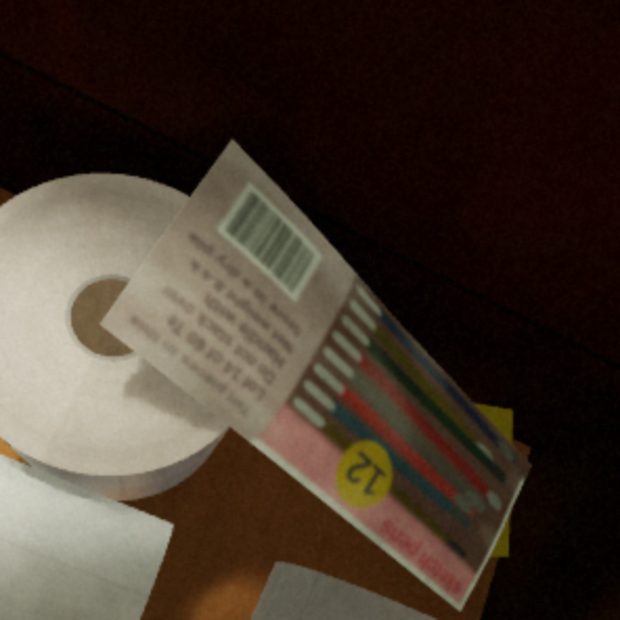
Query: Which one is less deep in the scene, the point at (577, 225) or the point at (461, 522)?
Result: point at (577, 225)
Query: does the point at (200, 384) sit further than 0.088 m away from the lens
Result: yep
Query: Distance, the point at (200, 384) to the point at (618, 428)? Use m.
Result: 0.169
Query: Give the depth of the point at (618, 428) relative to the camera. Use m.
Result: 0.251
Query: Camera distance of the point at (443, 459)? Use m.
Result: 0.228
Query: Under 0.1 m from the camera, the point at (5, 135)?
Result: nope
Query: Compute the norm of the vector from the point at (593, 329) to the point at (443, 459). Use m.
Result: 0.064
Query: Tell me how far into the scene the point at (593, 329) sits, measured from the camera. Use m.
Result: 0.211
